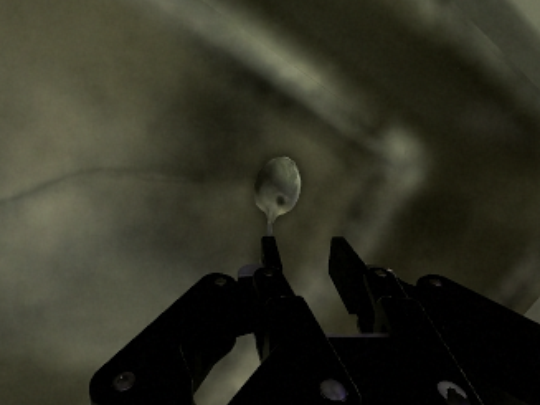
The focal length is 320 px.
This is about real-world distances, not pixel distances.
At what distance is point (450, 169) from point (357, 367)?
0.180 m

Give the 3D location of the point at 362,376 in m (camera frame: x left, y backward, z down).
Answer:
(-0.022, -0.082, 0.043)

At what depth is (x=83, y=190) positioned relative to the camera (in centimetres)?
21.8

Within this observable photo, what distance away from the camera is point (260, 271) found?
4.84 inches

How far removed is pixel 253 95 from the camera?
0.223 meters

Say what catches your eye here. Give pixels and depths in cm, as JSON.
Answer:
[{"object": "spoon", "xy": [283, 185], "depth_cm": 25.0}]

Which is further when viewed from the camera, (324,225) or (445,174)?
(324,225)

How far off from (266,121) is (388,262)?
13.9cm

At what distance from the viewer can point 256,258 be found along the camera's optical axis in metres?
0.271

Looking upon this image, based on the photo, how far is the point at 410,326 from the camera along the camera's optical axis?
92 mm

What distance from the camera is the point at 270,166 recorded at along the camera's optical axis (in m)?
0.239

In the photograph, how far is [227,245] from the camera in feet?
0.853

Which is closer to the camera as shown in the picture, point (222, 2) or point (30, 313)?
point (222, 2)

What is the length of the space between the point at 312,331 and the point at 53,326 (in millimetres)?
256

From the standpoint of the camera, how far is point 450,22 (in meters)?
0.111

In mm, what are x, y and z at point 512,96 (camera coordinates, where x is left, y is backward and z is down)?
(-95, -132, -43)

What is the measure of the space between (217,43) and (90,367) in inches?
11.17

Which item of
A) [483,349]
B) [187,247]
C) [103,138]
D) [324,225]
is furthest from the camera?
[324,225]
